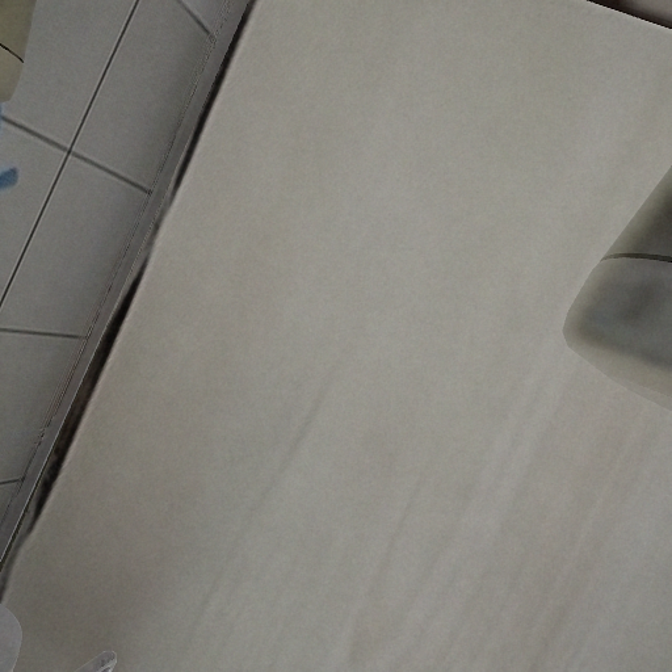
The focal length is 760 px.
- farther item, pixel (x=0, y=75) vs pixel (x=667, y=297): Pixel (x=0, y=75)
- pixel (x=612, y=353) camera range: 77 millimeters
- depth difference (pixel (x=4, y=24) farther than pixel (x=625, y=340)): 88 millimeters
- pixel (x=625, y=243) depth estimate: 84 millimeters
- lens-to-pixel (x=621, y=301) distance: 77 millimeters
- true distance pixel (x=0, y=75) to pixel (x=612, y=353): 148 millimeters
- distance pixel (x=4, y=24) to pixel (x=621, y=301): 146 millimeters
- spatial distance pixel (x=667, y=297) to pixel (x=625, y=340): 6 millimeters
